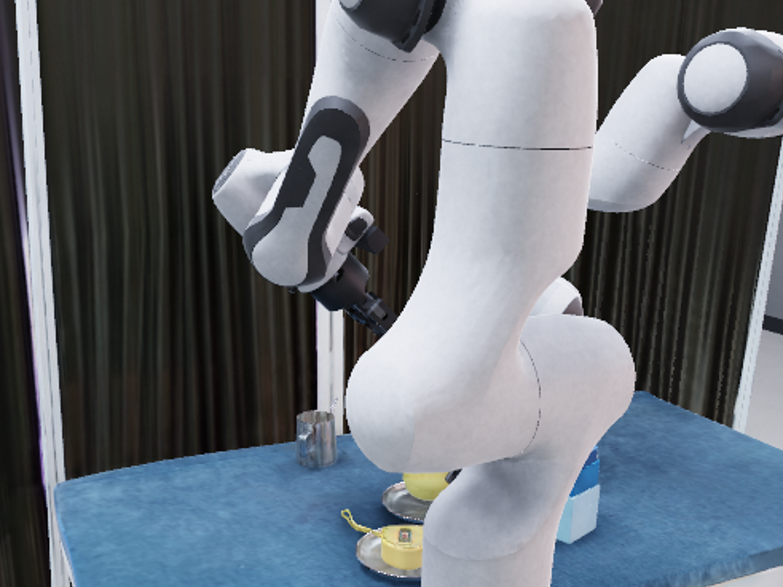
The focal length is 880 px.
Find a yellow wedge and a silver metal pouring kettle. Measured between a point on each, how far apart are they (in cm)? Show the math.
Yellow wedge: at (405, 547), depth ≈ 110.3 cm
Silver metal pouring kettle: at (314, 434), depth ≈ 141.0 cm
Offset across the image ≈ 18.1 cm
Depth offset = 141.0 - 110.3 = 30.7 cm
Straight-line distance = √(offset across the image² + depth offset²) = √(18.1² + 30.7²) = 35.6 cm
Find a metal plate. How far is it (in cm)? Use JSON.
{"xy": [364, 547], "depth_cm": 116.0}
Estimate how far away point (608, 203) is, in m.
1.08
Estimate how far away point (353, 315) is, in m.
1.16
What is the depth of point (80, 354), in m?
1.40
